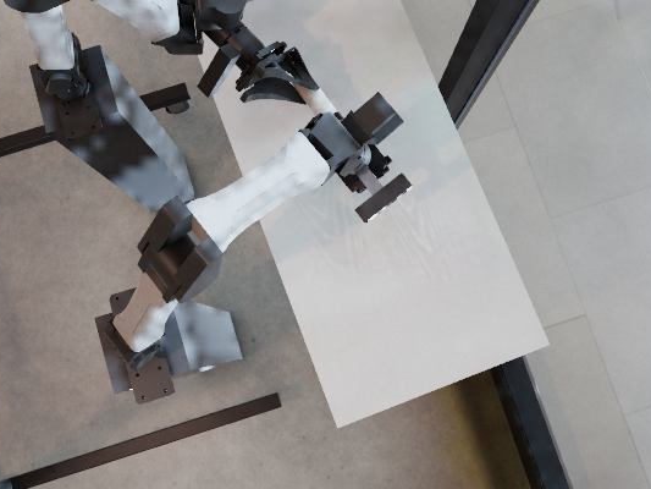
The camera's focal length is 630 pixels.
**Question:** Estimate how far from the lens the spot at pixel column 501, row 281 is. Tell me briefly.
**Answer:** Somewhere near 1.14m.

**Question:** How far does the spot at pixel column 49, row 122 sit from the spot at pixel column 429, row 487? Tell me briefly.
**Answer:** It's about 1.36m.

**Question:** distance from camera to the spot at pixel column 49, row 122? Tell me briefly.
**Answer:** Somewhere near 1.18m.

